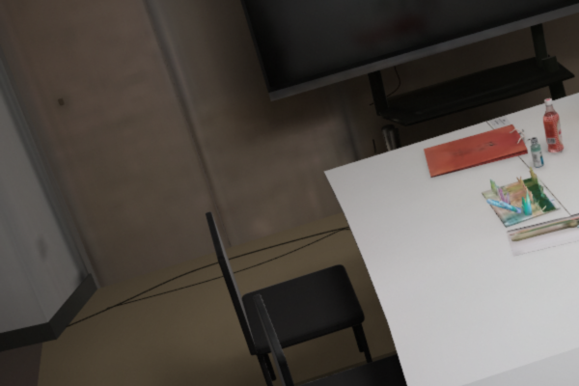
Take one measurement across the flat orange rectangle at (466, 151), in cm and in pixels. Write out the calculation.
Real size ~ 41.1 cm
Endpoints: (426, 162), (524, 137)
Size in the image = sqrt((524 - 426)**2 + (162 - 137)**2) = 101 px
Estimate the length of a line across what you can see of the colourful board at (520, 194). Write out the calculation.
Real size ~ 21.1 cm
Endpoints: (490, 205), (545, 186)
Size in the image = sqrt((545 - 490)**2 + (205 - 186)**2) = 58 px
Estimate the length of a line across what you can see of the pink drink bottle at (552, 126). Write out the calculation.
Real size ~ 19.1 cm
Endpoints: (549, 105), (556, 152)
Size in the image = sqrt((556 - 549)**2 + (152 - 105)**2) = 48 px
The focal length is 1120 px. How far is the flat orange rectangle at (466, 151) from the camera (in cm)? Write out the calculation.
Depth = focal length * real size / size in the image = 1120 * 41.1 / 101 = 455.8 cm
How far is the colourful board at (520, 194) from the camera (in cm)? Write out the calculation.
Depth = focal length * real size / size in the image = 1120 * 21.1 / 58 = 407.4 cm
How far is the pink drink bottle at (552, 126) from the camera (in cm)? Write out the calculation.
Depth = focal length * real size / size in the image = 1120 * 19.1 / 48 = 445.7 cm
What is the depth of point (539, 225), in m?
3.90
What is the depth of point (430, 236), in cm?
403.1
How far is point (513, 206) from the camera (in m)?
4.01
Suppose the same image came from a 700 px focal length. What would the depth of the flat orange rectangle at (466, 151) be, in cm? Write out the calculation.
Depth = focal length * real size / size in the image = 700 * 41.1 / 101 = 284.9 cm
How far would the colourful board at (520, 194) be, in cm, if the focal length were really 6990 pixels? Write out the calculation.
Depth = focal length * real size / size in the image = 6990 * 21.1 / 58 = 2542.9 cm
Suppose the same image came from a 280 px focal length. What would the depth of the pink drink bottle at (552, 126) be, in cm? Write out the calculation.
Depth = focal length * real size / size in the image = 280 * 19.1 / 48 = 111.4 cm
